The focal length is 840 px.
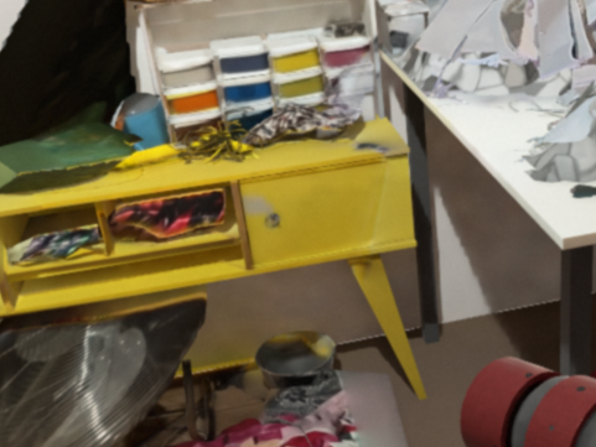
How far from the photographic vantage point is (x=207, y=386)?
2306mm

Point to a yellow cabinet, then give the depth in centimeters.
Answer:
[346,197], 187.5 centimeters

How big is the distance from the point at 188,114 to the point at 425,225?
677mm

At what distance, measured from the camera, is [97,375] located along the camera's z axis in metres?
1.997

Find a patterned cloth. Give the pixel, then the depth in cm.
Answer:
[286, 124], 193.0 cm

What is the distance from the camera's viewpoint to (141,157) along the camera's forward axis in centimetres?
190.1

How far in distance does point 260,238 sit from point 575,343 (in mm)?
767

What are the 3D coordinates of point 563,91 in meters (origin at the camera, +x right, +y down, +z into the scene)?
(0.501, -0.252, 1.540)

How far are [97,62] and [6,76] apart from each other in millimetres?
190

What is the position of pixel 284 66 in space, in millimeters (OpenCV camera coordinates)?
(-29, -361, 1950)

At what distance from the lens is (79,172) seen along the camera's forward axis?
5.913ft

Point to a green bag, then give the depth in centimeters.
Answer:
(42, 172), 177.3 centimeters

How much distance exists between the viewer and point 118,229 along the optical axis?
1892 millimetres

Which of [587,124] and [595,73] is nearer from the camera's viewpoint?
[587,124]

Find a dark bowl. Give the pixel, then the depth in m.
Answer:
(298, 348), 2.310 m

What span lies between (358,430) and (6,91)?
1083 mm

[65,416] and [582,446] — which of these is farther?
[65,416]

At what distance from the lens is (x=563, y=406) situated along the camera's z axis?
1.809 feet

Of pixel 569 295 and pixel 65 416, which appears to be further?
pixel 65 416

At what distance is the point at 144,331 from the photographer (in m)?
1.987

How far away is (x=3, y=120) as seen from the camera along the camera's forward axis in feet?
6.425
